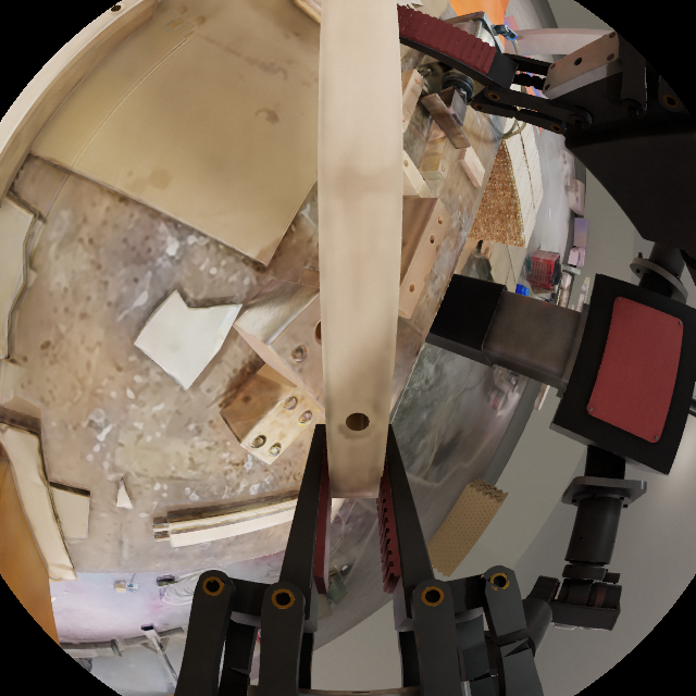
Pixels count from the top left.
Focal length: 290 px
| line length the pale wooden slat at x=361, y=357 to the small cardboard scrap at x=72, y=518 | 13.3 inches |
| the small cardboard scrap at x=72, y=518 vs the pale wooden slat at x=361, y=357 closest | The pale wooden slat |
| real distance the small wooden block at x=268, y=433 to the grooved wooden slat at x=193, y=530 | 6.9 inches |
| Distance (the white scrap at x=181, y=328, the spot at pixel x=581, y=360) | 23.0 inches |
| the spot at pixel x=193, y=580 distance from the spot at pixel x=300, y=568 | 74.5 inches |
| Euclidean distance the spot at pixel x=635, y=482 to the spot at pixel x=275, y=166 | 26.1 inches |
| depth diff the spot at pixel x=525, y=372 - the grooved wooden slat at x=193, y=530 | 11.2 inches |
